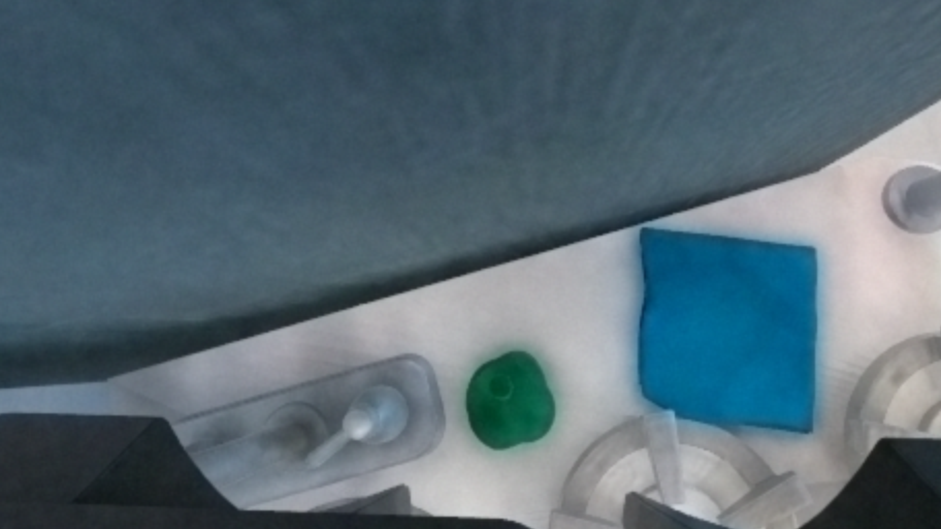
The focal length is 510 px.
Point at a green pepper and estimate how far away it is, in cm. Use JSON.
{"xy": [506, 387], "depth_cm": 26.2}
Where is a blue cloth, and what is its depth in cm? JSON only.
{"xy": [706, 288], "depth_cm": 29.6}
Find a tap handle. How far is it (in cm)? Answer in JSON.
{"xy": [372, 426], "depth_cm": 24.2}
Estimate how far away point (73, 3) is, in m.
0.07
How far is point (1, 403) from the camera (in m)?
0.25
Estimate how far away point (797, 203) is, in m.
0.31
